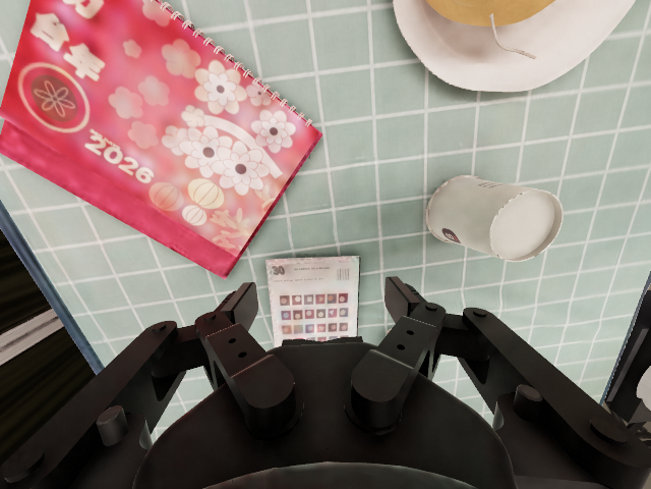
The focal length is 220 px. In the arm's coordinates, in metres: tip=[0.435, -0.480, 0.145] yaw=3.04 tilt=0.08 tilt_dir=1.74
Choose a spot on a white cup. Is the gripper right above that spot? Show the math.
White cup: at (495, 230)
Where the gripper would land: (318, 247)
Error right in the image ≈ 0.133 m
Error up in the image ≈ 0.032 m
Image right, in the arm's axes = (cos(yaw), sin(yaw)) = (cos(3.04), sin(3.04)) = (-0.995, 0.101)
Image up, in the arm's axes = (-sin(yaw), cos(yaw)) = (-0.101, -0.995)
Move = error right × image right + error up × image up = 0.133 × (-0.995, 0.101) + 0.032 × (-0.101, -0.995) = (-0.136, -0.018) m
Target = tip + move = (0.435, -0.480) + (-0.136, -0.018) = (0.299, -0.498) m
Length of the move = √((-0.136)² + (-0.018)²) = 0.137 m
Lined up (within 0.02 m)? 0.137 ≥ 0.02, so no
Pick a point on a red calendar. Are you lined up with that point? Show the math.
Red calendar: at (70, 84)
Where the gripper would land: (318, 247)
Error right in the image ≈ -0.189 m
Error up in the image ≈ 0.147 m
Image right, in the arm's axes = (cos(yaw), sin(yaw)) = (cos(3.04), sin(3.04)) = (-0.995, 0.101)
Image up, in the arm's axes = (-sin(yaw), cos(yaw)) = (-0.101, -0.995)
Move = error right × image right + error up × image up = -0.189 × (-0.995, 0.101) + 0.147 × (-0.101, -0.995) = (0.173, -0.165) m
Target = tip + move = (0.435, -0.480) + (0.173, -0.165) = (0.608, -0.645) m
Length of the move = √(0.173² + (-0.165)²) = 0.239 m
Lined up (within 0.02 m)? 0.239 ≥ 0.02, so no
